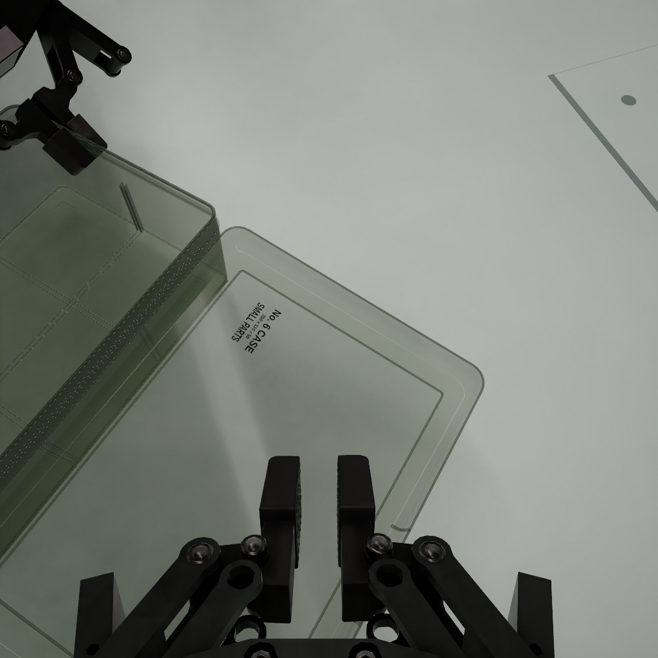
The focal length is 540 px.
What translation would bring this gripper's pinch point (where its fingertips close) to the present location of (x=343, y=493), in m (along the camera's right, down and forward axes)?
(0.006, -0.002, -0.016)

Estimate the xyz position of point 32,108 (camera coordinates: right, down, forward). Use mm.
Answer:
(-122, -91, 223)

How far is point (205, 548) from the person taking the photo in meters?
0.103

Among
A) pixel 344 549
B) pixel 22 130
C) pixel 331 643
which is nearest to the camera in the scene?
pixel 331 643

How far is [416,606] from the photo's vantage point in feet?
0.304

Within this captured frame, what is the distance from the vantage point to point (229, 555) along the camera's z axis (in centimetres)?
10.6

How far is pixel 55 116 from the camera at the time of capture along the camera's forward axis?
0.229 meters

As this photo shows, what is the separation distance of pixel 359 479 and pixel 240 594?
0.037m

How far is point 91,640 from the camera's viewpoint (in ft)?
0.294

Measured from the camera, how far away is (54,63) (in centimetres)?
23.8

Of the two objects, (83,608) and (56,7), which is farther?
(56,7)

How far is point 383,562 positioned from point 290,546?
0.064ft

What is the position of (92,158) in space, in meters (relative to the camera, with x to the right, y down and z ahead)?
(-0.102, -0.074, 0.234)

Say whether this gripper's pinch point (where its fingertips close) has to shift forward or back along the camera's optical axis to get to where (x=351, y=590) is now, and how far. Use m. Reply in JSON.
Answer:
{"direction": "back", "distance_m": 0.031}

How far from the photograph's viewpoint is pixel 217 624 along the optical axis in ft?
0.294

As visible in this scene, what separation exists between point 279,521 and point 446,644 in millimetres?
42

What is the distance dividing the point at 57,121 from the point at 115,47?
0.042 metres

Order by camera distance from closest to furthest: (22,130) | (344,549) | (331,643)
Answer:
(331,643), (344,549), (22,130)

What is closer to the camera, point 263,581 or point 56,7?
point 263,581

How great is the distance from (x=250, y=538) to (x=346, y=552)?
0.019 meters

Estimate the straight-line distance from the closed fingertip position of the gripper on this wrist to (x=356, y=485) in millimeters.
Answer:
16

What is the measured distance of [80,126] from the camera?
231 millimetres

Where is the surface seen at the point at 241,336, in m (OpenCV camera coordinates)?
(-0.034, 0.003, 0.209)

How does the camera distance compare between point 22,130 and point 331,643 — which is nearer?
point 331,643

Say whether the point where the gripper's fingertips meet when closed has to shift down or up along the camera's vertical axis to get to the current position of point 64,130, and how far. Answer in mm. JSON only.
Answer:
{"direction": "up", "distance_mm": 121}

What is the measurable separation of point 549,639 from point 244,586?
0.055 meters

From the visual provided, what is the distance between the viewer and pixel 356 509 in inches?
4.46
